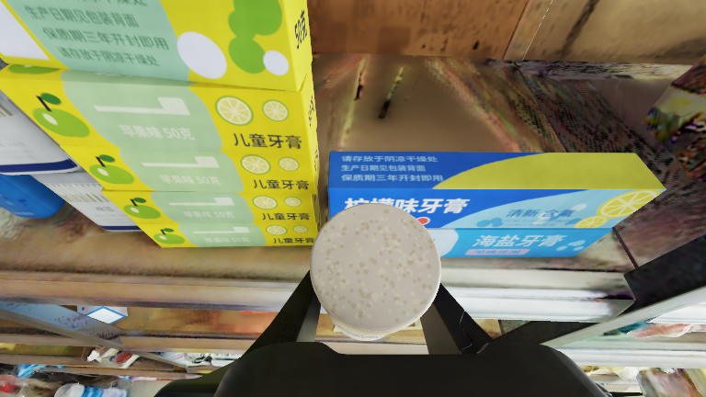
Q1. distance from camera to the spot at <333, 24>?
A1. 450 mm.

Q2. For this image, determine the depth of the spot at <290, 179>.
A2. 184 mm.

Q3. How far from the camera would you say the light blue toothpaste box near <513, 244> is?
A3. 242 mm.

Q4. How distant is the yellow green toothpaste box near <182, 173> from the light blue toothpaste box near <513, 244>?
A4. 258 mm.

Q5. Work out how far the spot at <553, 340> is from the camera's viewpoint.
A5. 344 mm.

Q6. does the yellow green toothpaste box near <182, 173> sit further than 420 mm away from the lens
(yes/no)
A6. No.

